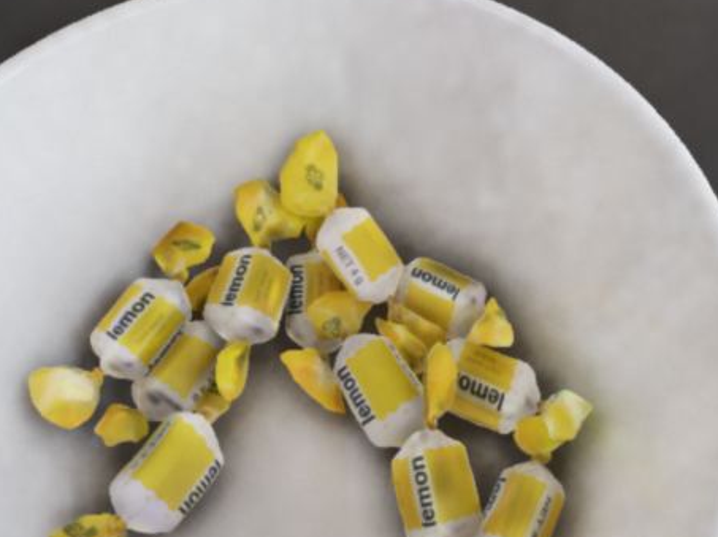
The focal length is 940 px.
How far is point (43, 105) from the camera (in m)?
0.199
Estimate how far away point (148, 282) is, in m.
0.217
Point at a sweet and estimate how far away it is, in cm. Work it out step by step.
Location: (425, 468)
Edge pixels: (393, 475), (468, 463)
Span in the image = √((468 - 393)² + (475 - 463)²) = 76 px
Actual span ≈ 1.6 cm
Depth = focal length × actual span / span in the image = 940 × 1.6 / 76 = 19.8 cm
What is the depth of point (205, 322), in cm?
21.8
